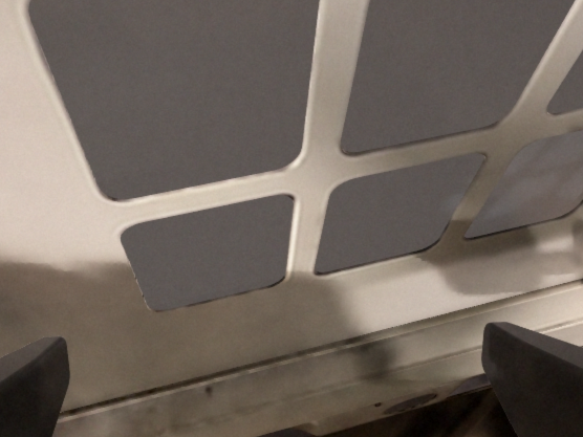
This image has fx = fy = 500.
distance from camera to the point at column 337, row 436? 1157 mm.
Say the depth of the point at column 204, row 417. 373 mm.
The point at column 540, row 119 further away than the point at column 542, row 60? Reply YES or NO. YES.
How far into the scene is the point at column 98, row 361, counting from the camera? 303 mm.
Does the camera see the point at column 542, row 134 from a shorter distance than the point at column 249, row 192? Reply YES or NO. NO.
